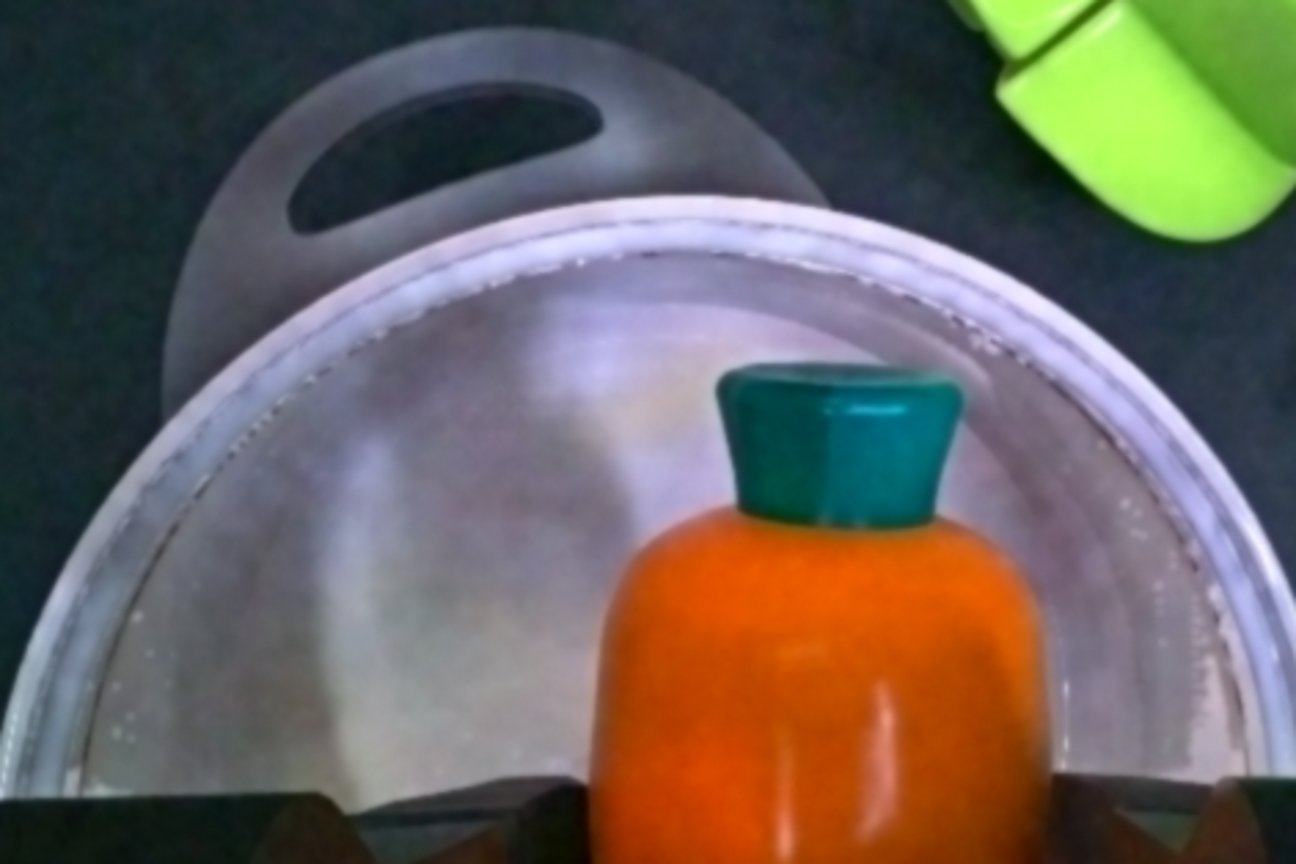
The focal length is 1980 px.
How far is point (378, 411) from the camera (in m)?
0.215
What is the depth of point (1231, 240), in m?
0.232
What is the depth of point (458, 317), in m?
0.211
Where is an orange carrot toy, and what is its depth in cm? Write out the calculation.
Pixel: (848, 815)
Opposite edges: (595, 694), (1047, 694)
Apparent span = 1047 - 595 = 452 px
Actual span: about 3.5 cm
Depth = focal length * actual span / apparent span = 1980 * 3.5 / 452 = 15.3 cm
